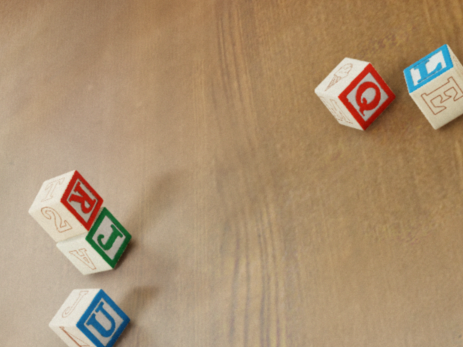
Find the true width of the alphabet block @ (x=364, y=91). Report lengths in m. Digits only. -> 0.041
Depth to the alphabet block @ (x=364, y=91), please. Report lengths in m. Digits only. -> 1.044
